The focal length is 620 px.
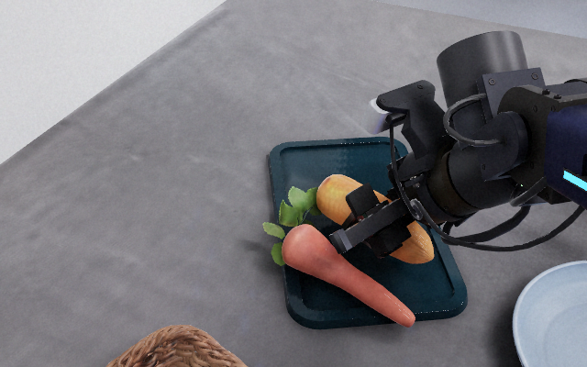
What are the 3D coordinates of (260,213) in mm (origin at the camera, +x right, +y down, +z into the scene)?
(-35, 31, 650)

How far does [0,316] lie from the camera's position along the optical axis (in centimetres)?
54.2

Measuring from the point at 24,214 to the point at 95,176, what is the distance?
0.285ft

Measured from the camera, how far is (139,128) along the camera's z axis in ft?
2.531

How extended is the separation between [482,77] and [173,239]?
345 mm

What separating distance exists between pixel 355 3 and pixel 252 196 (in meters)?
0.546

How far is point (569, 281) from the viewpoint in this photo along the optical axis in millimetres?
559

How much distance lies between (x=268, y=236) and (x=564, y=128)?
1.162ft

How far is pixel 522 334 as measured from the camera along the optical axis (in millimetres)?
513

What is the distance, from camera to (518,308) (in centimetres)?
51.5

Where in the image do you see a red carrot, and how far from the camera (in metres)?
[302,247], 0.549 metres

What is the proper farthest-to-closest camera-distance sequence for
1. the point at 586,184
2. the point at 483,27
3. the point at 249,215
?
the point at 483,27 > the point at 249,215 > the point at 586,184

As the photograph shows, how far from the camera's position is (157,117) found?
79.1 centimetres

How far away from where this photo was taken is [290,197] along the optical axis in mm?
587

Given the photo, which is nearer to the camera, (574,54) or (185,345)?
(185,345)

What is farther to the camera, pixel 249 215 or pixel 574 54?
pixel 574 54

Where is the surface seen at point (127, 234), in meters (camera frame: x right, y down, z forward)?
(-0.167, 0.052, 0.624)

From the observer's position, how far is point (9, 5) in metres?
0.670
